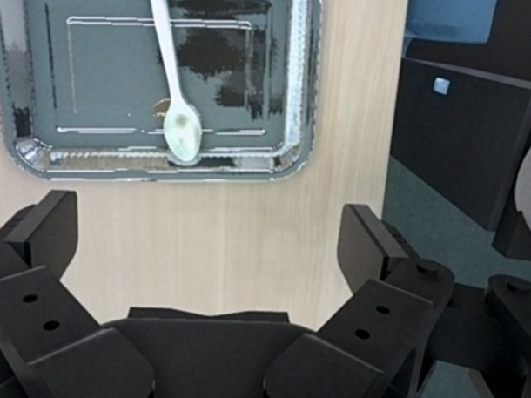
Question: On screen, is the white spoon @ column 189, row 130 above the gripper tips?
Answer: yes

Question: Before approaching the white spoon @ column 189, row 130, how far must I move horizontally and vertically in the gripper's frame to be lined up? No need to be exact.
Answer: 0.02 metres to the left; 0.03 metres down

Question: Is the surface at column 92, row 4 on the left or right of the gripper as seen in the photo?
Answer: left

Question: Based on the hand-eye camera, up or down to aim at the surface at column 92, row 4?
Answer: up

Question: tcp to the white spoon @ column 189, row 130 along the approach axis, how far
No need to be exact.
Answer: about 0.24 metres

